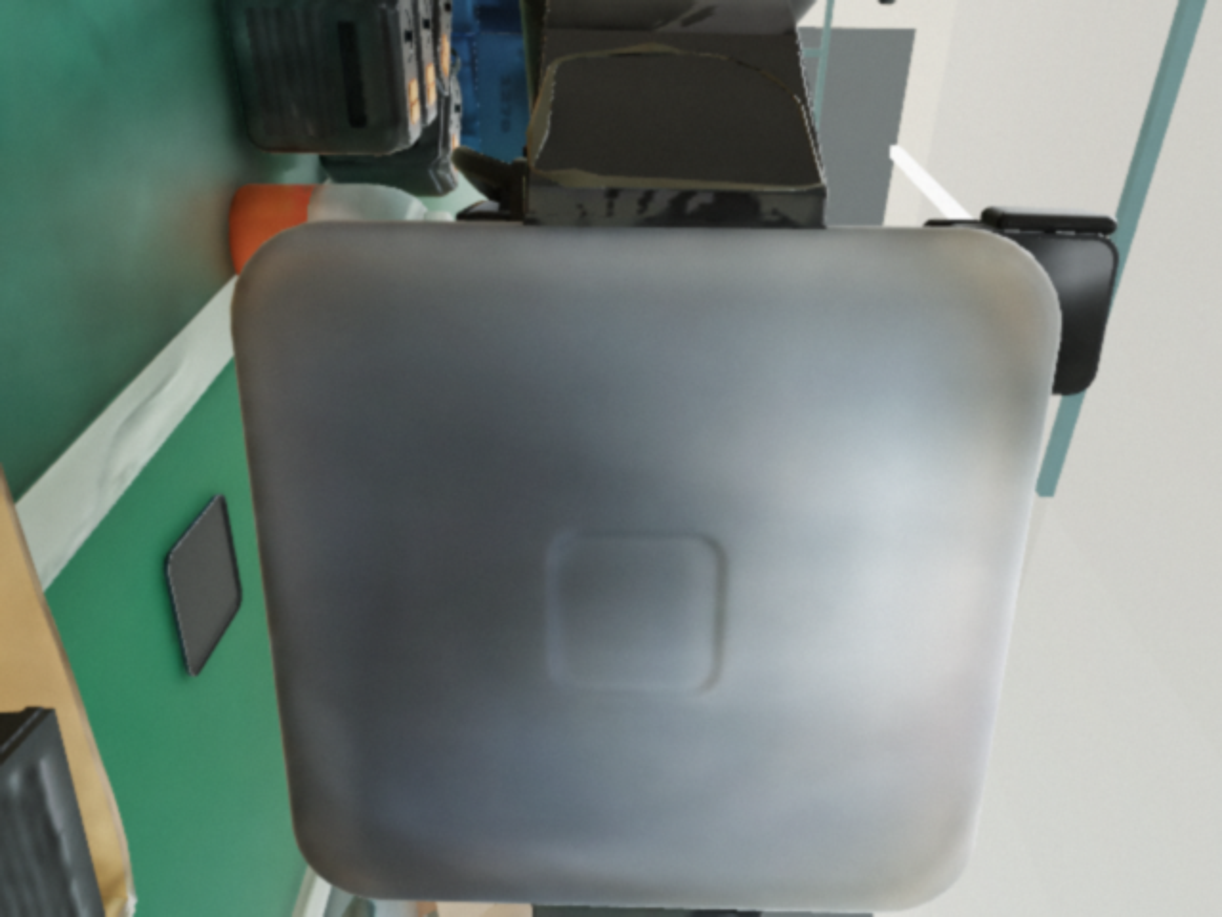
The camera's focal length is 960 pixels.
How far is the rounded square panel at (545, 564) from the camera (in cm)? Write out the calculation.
True size ≈ 7.3 cm
Edge pixels: (259, 561), (1021, 571)
Apparent size = sqrt((1021 - 259)^2 + (571 - 561)^2) = 762 px
Distance from the camera = focal length * true size / apparent size = 960 * 7.3 / 762 = 9.2 cm
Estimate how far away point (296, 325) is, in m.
0.085
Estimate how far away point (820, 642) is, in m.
0.094
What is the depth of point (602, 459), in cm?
8.8
